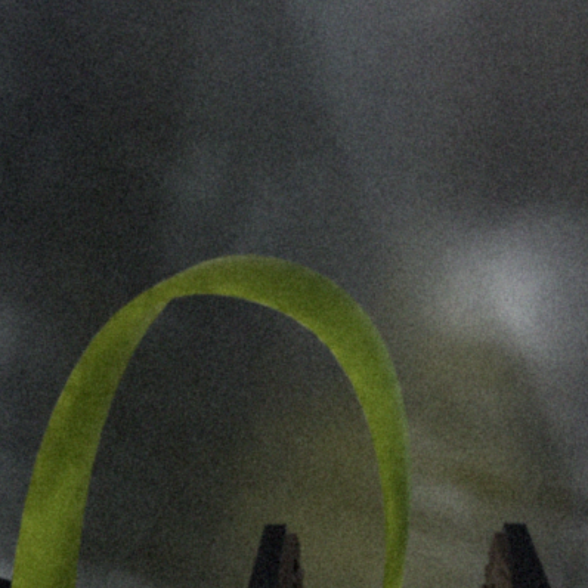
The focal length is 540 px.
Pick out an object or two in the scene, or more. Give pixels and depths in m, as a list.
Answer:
- yellow-green bag (245,275): 0.107 m

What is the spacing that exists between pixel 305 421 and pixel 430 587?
126 mm

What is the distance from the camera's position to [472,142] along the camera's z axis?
222 mm

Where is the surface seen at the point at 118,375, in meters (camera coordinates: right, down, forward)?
(-0.041, 0.020, 0.134)

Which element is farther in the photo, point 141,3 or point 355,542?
point 355,542

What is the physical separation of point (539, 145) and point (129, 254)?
0.205 metres

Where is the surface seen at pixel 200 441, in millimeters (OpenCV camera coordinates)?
(-53, 86, 321)

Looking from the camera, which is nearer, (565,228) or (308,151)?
(565,228)

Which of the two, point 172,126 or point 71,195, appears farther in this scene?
point 71,195

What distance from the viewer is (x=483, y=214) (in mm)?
229

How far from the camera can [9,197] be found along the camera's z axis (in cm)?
30.7

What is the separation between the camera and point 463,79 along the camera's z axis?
0.708ft

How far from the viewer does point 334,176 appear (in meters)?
0.246

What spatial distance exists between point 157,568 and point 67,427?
293 mm

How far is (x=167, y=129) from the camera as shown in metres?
0.265

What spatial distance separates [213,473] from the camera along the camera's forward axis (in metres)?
0.326

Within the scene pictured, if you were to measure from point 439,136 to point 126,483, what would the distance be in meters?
0.278

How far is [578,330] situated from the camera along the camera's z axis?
230 millimetres
